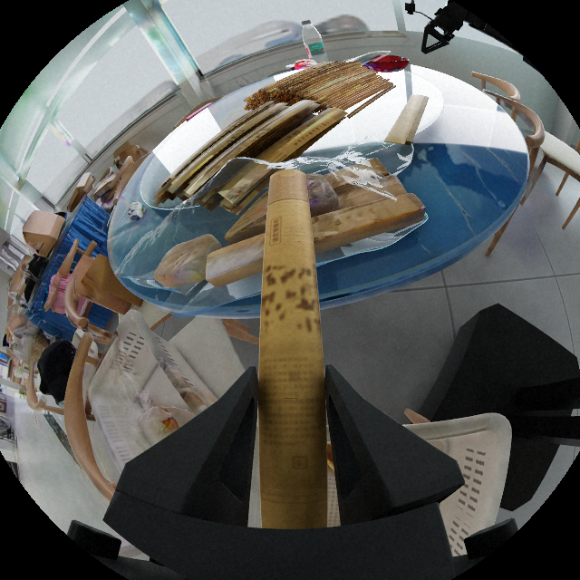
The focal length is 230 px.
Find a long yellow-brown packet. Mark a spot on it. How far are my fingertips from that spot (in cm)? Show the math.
Where the fingertips would meet: pixel (291, 374), depth ≈ 10.6 cm
Long yellow-brown packet: pixel (288, 494), depth ≈ 7.5 cm
Forward = object depth - fingertip depth = 7.5 - 10.6 = -3.1 cm
Right of the fingertips ≈ -0.1 cm
Down from the fingertips ≈ 5.2 cm
Distance = √(forward² + right² + down²) = √((-3.1)² + (-0.1)² + 5.2²) = 6.1 cm
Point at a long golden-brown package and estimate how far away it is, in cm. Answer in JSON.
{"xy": [387, 216], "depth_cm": 21.7}
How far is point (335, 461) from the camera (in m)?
0.075
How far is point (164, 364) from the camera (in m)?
0.414
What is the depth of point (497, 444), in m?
0.187
